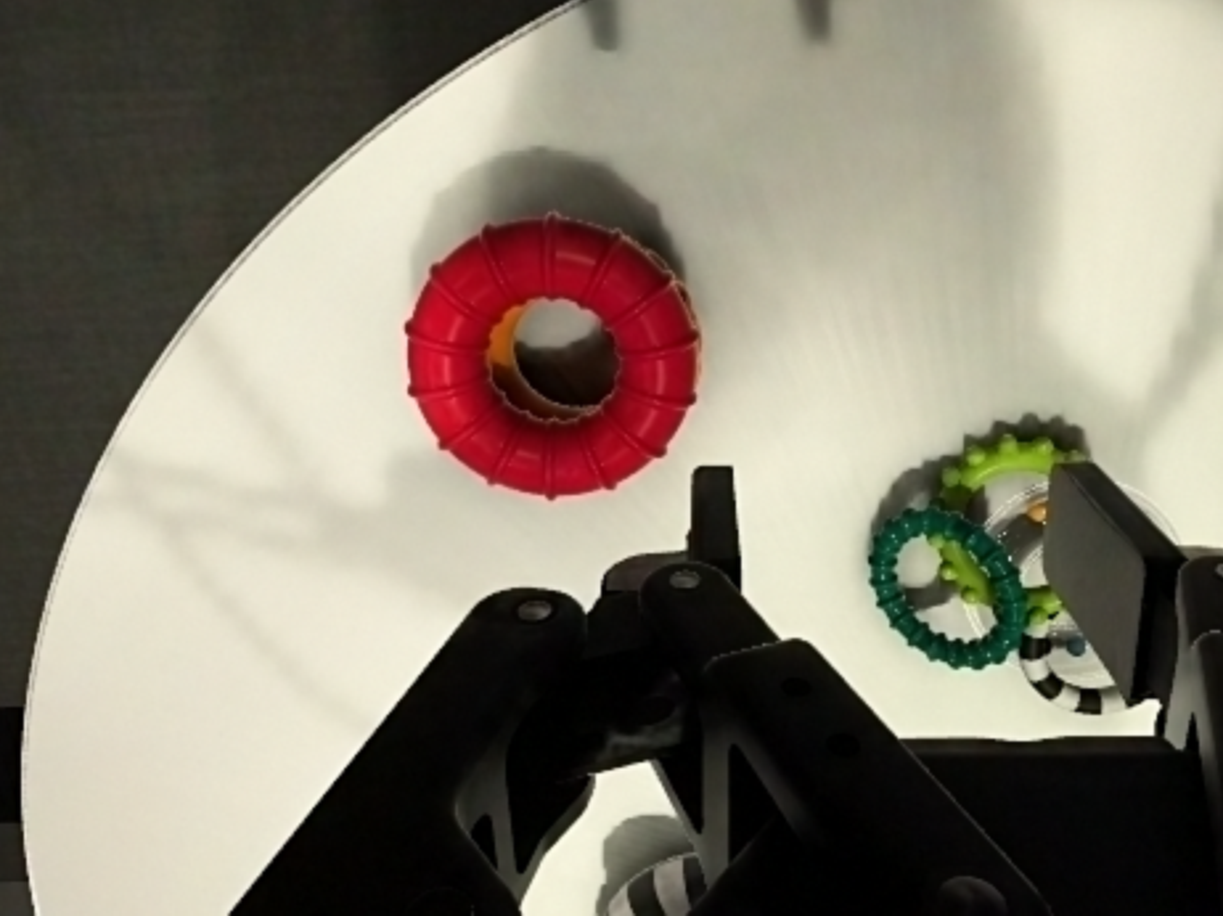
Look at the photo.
object width the dark green ring near (885,546):
6.2 cm
object width the red ring near (636,419):
9.1 cm
closest between the light green ring near (949,499) and the red ring near (636,419):
The red ring
lens-to-dark green ring near (885,546) distance:
37.0 cm
